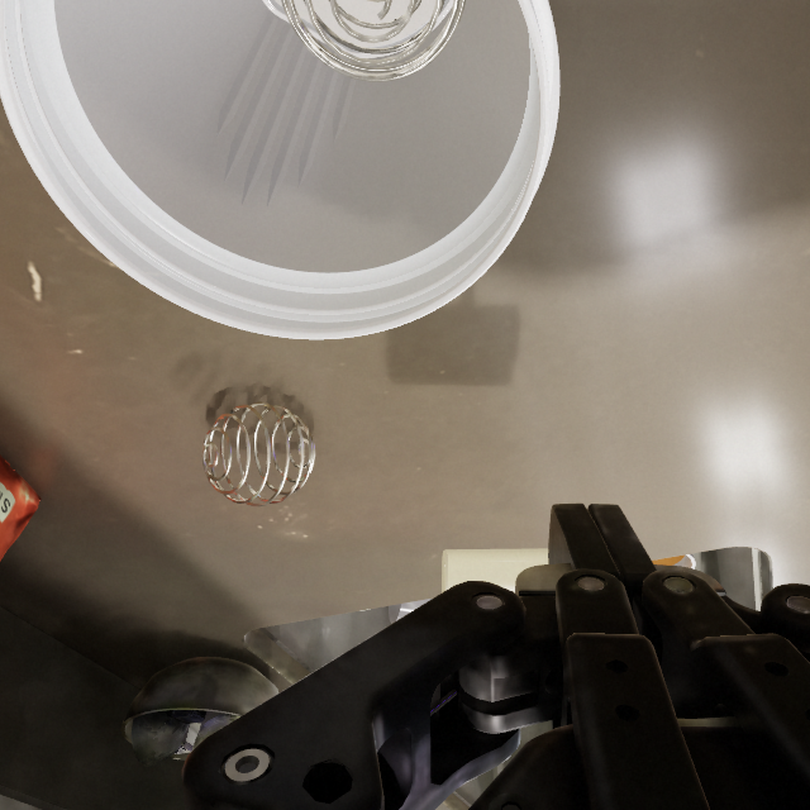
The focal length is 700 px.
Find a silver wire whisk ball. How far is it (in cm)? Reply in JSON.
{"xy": [272, 444], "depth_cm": 36.5}
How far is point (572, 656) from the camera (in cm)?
9.4
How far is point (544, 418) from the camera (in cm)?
35.9
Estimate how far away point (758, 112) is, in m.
0.244
